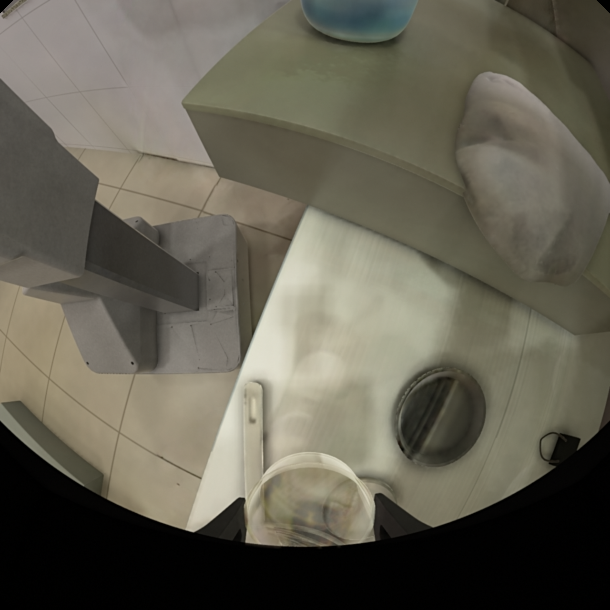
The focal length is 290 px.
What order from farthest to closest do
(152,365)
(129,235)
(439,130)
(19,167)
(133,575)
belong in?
(152,365) > (129,235) > (19,167) > (439,130) > (133,575)

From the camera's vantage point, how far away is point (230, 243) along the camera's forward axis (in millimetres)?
870

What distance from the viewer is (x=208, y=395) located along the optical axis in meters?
1.042

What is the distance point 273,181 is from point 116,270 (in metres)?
0.365

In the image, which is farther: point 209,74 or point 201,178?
point 201,178

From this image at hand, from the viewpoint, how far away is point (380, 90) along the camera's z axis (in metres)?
0.151

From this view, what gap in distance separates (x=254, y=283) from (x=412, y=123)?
993mm

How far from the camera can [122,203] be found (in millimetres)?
1176

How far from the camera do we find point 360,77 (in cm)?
15.4

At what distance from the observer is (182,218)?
115.3 cm

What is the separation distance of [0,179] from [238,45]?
274mm

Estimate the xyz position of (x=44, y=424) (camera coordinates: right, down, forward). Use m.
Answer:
(-1.388, 0.639, 1.012)

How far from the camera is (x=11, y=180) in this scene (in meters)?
0.176

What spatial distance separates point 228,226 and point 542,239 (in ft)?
2.860

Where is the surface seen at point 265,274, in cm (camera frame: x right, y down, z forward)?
(-15.3, -11.7, 110.9)

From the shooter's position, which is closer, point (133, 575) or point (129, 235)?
point (133, 575)

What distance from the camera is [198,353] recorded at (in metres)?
0.820
